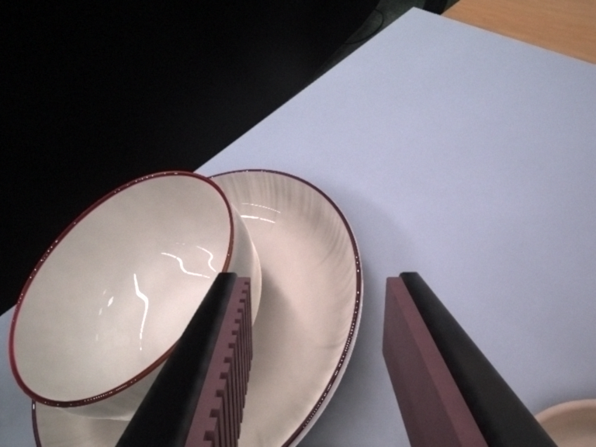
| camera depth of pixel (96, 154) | 120.7 centimetres |
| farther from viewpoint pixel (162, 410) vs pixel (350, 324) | Pixel (350, 324) |
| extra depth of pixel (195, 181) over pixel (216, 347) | 15.5 centimetres |
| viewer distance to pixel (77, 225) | 24.6 centimetres |
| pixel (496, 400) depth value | 6.3 centimetres |
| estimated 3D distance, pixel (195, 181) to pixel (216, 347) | 16.4 centimetres |
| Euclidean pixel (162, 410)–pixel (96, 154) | 126.4 centimetres |
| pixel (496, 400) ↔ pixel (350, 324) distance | 13.4 centimetres |
